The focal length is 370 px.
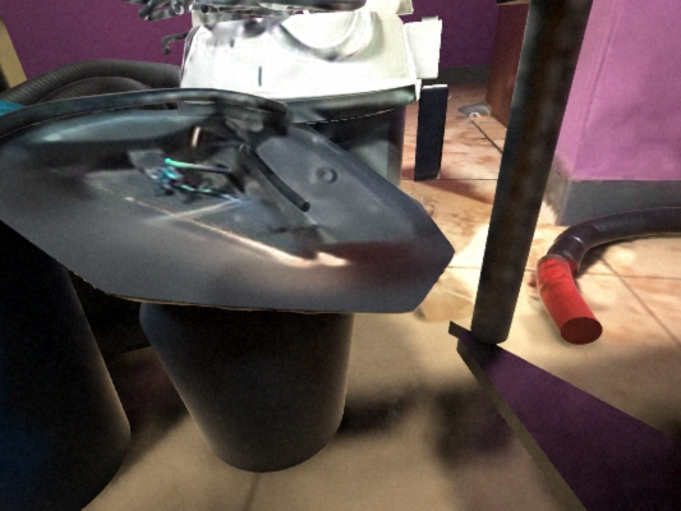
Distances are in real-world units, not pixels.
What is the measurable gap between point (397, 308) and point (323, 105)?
0.188m

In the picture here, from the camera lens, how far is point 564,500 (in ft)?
0.490

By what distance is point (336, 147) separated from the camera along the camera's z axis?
13.04 inches

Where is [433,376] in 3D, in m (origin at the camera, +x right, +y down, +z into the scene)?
(0.095, 0.124, 0.390)

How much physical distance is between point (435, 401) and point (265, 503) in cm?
17.6

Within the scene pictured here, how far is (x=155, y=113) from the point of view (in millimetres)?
261

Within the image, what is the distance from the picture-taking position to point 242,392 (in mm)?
237

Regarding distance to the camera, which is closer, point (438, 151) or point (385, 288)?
point (385, 288)

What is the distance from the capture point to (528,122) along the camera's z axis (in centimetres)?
15.5

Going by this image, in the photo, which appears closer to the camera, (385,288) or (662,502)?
(662,502)

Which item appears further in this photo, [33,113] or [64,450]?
[64,450]

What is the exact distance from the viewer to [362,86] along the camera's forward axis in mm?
318

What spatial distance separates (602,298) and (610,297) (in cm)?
1.1

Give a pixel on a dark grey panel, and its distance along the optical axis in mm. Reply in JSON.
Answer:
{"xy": [180, 196], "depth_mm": 246}

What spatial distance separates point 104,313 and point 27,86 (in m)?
0.253

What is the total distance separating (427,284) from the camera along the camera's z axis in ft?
0.769

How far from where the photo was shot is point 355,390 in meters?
0.375

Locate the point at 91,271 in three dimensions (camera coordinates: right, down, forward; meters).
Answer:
(-0.122, 0.008, 0.172)
